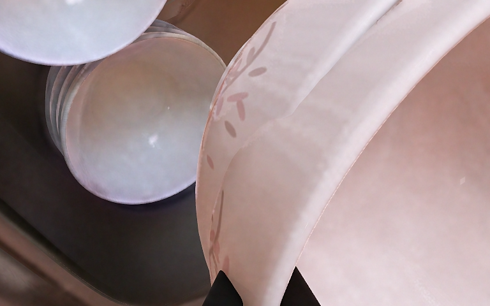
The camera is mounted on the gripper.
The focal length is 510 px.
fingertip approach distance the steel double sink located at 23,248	0.113 metres
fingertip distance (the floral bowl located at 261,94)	0.036 metres
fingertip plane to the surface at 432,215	0.053 metres
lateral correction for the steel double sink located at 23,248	left
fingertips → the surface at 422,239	0.080 metres
